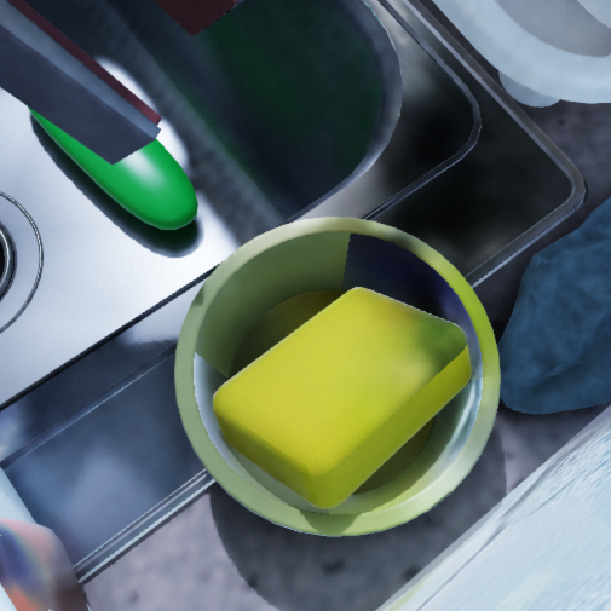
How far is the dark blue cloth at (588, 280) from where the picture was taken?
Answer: About 23.3cm.
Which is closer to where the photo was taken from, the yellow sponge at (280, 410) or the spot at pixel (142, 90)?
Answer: The yellow sponge at (280, 410).
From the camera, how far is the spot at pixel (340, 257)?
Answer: About 22.3cm.
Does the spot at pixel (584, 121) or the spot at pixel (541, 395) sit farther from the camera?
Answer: The spot at pixel (584, 121).
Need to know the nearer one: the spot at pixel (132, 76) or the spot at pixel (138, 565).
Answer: The spot at pixel (138, 565).
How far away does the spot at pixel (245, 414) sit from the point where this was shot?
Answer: About 19.0cm.
